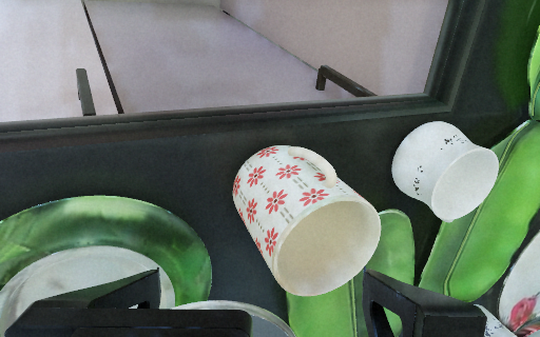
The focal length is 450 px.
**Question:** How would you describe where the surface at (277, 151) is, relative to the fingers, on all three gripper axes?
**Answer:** Right by 1.0 cm, up by 2.7 cm, forward by 14.6 cm.

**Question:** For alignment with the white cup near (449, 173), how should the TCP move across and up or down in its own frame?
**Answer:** Right by 17.7 cm, down by 1.5 cm.

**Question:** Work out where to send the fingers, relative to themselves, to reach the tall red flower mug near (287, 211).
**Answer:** Right by 1.5 cm, up by 0.3 cm, forward by 8.1 cm.

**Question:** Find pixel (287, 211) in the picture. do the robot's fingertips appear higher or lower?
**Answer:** Lower.

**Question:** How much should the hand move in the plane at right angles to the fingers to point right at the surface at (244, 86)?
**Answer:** Left by 2.9 cm, up by 5.1 cm.

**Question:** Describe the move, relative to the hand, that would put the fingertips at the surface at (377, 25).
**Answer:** Right by 13.2 cm, up by 12.5 cm, forward by 37.9 cm.

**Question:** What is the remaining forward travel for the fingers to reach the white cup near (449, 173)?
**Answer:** 23.0 cm.

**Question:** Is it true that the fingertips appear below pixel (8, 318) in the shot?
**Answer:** No.

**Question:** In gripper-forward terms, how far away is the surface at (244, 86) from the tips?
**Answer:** 39.7 cm.

